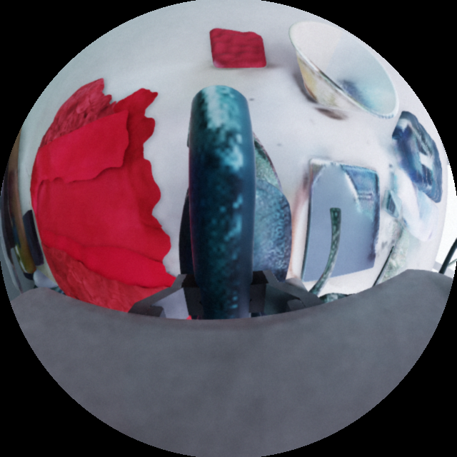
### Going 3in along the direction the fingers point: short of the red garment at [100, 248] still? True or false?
True.

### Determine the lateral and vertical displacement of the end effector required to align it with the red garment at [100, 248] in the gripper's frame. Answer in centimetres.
It's 24.1cm left and 3.3cm down in the gripper's frame.

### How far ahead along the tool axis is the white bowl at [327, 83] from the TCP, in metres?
0.048m in the pointing direction.

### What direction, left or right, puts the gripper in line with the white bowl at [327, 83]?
Easy: right.

